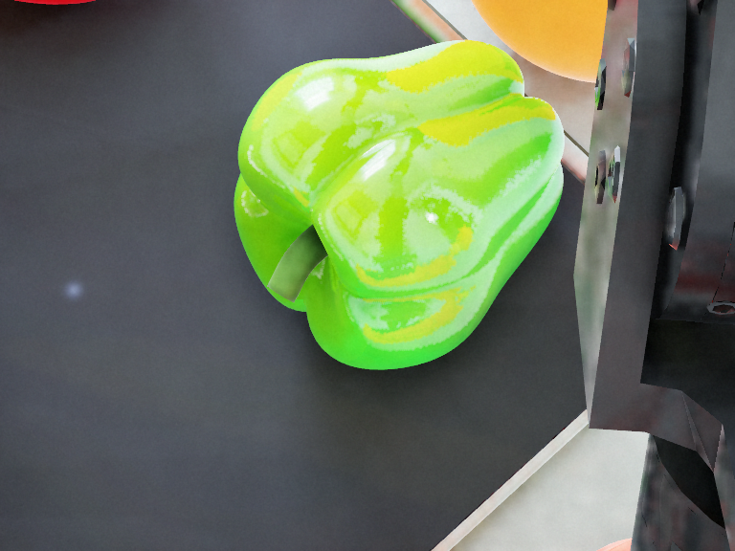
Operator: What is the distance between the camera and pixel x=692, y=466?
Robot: 9.7 in
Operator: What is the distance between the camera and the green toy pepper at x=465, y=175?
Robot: 16.2 in
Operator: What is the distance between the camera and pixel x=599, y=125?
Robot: 9.4 in
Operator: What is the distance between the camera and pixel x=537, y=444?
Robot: 18.0 in
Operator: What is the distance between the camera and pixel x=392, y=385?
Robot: 18.2 in
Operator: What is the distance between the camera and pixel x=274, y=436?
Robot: 18.0 in
